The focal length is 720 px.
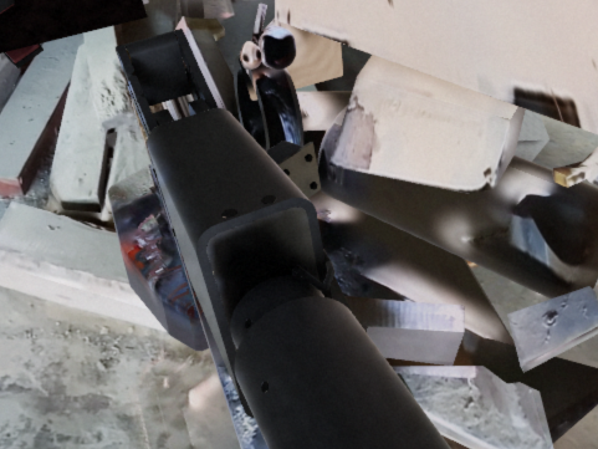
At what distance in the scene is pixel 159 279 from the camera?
2.026 ft

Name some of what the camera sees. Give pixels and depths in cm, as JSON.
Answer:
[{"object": "black rectangular block", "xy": [111, 6], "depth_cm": 51.4}]

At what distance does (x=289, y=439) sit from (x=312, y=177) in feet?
0.569

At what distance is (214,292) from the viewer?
0.837 feet

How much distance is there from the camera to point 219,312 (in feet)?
0.854

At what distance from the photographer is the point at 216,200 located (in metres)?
0.254

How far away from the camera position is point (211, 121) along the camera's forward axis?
0.310 meters

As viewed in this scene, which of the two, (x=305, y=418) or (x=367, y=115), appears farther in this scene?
(x=367, y=115)

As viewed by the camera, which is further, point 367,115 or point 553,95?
point 367,115

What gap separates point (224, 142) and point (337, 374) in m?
0.118

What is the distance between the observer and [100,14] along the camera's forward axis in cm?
51.7

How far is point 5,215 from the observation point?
1.815 meters

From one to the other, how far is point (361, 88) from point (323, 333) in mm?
327

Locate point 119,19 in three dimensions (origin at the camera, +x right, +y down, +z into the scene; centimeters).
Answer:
(-12.9, -14.8, 52.6)

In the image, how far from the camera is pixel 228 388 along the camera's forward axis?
0.534m

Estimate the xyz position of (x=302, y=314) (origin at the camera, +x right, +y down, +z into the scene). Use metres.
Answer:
(0.001, 0.029, 0.236)

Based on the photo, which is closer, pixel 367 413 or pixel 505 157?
pixel 367 413

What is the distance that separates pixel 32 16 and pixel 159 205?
21.9cm
